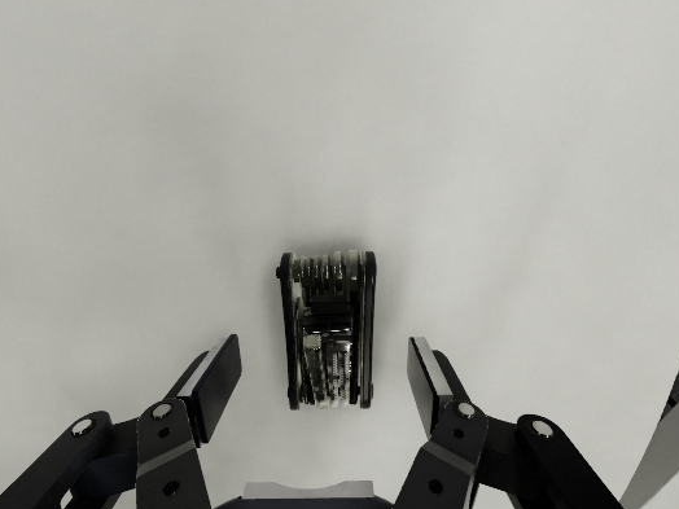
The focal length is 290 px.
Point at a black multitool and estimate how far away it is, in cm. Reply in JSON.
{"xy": [337, 333], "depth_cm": 12.7}
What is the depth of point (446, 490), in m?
0.062
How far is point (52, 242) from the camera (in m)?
0.148
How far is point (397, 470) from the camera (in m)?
0.191
